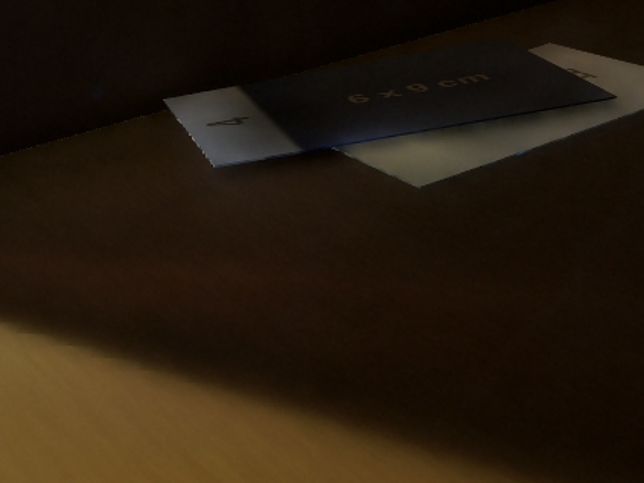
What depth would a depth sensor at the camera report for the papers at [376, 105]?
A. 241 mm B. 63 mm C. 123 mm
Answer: A
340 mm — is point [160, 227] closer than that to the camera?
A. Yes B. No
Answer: A
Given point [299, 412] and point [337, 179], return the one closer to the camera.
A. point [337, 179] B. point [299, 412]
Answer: B
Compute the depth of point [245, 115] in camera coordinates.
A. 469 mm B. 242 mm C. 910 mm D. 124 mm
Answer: B
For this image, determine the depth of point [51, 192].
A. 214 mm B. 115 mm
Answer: A
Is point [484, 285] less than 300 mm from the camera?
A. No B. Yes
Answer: B
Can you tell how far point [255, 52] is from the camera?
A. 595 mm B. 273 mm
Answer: B
